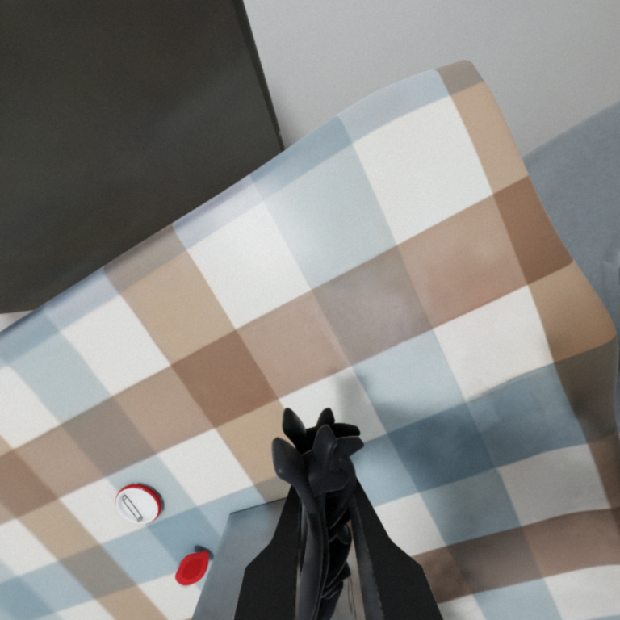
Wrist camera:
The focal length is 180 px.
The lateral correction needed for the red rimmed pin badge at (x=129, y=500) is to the left.
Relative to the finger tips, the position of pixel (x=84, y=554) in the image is lower.
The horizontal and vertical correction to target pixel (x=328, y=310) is 0.8 cm to the right and 5.9 cm up.
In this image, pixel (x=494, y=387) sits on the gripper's right.
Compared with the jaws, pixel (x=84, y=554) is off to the left.
